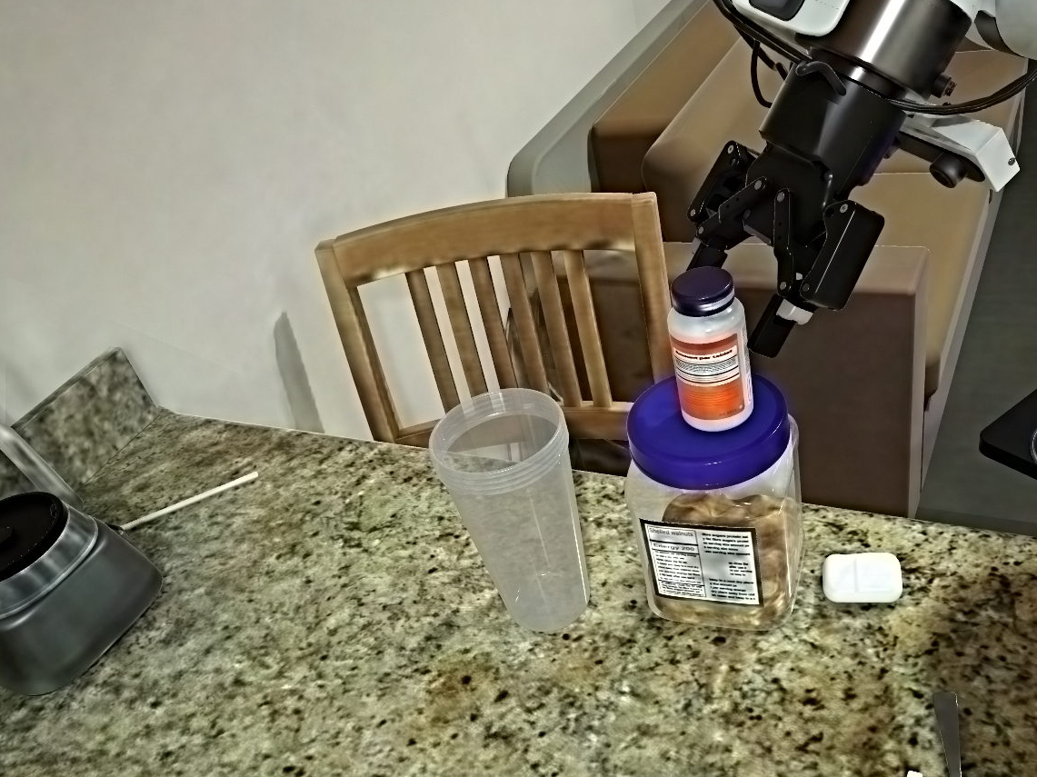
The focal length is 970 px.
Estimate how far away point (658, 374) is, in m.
1.33
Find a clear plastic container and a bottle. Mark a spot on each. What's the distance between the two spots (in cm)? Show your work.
Clear plastic container: pixel (519, 495), depth ≈ 68.1 cm
Bottle: pixel (708, 390), depth ≈ 64.4 cm
Difference in the image plane ≈ 14.5 cm
Depth difference = 68.1 - 64.4 = 3.7 cm
Total distance = sqrt(difference in the image plane^2 + depth difference^2) = sqrt(14.5^2 + 3.7^2) = 15.0 cm
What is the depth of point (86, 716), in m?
0.84
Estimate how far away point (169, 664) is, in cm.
86.9
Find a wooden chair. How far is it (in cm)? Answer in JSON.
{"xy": [383, 255], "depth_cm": 132.9}
